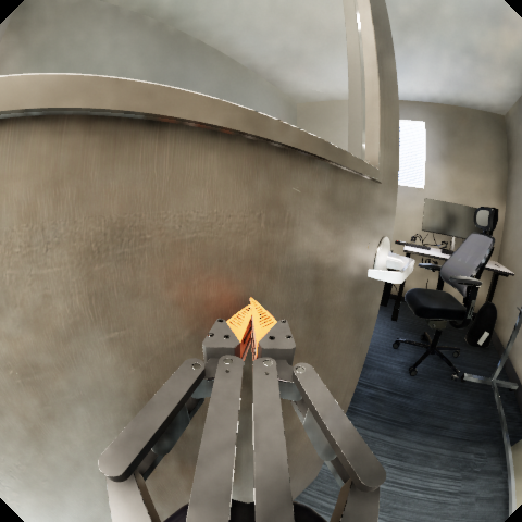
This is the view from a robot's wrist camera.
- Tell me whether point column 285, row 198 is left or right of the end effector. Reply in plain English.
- Compared with the jaws, point column 285, row 198 is off to the right.
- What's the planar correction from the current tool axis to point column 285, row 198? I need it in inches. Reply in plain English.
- The sideways and vertical offset from the gripper's axis to point column 285, row 198 is 1.2 inches right and 3.5 inches up.
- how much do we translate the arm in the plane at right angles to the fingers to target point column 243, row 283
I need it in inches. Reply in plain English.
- To center point column 243, row 283 on the tool axis, the gripper moves 0.2 inches left and 1.0 inches up.
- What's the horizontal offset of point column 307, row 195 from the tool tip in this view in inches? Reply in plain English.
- The left-right offset of point column 307, row 195 with respect to the end effector is 2.2 inches right.
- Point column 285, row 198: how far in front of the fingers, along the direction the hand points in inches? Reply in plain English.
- In the pointing direction, the distance still to close between the jaws and point column 285, row 198 is 1.8 inches.
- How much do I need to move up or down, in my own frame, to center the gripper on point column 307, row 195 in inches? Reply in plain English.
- In gripper coordinates, the vertical delta from the gripper's pointing axis to point column 307, row 195 is 3.5 inches up.
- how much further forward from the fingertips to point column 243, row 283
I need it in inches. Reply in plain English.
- Looking down the gripper's axis, the fingertips are behind point column 243, row 283 by 0.3 inches.
